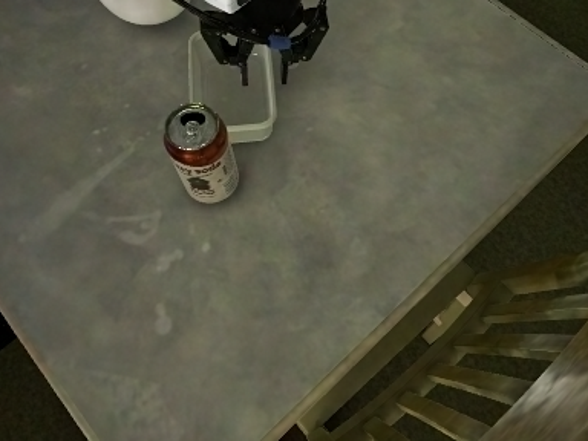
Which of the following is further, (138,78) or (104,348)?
(138,78)

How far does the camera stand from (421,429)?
118.4 centimetres

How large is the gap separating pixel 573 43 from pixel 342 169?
141.8 cm

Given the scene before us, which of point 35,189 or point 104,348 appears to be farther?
point 35,189

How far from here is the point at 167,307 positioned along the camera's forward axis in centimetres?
54.7

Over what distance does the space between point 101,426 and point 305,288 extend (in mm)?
251

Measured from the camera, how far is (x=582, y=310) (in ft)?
1.736

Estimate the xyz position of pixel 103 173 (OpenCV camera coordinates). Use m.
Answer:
(-0.235, -0.058, 0.612)

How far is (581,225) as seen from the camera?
1.374m

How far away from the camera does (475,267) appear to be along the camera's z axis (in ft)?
4.378

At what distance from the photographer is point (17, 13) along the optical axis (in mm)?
713

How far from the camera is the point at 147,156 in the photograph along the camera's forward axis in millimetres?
619

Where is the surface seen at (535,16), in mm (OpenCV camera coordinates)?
(812, -688, 1662)

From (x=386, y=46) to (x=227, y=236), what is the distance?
34.4 cm

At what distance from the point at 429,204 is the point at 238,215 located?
228 millimetres

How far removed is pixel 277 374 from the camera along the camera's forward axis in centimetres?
51.8

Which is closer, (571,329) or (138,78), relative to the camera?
(138,78)

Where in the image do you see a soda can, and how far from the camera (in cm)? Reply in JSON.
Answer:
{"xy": [201, 156], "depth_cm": 49.1}
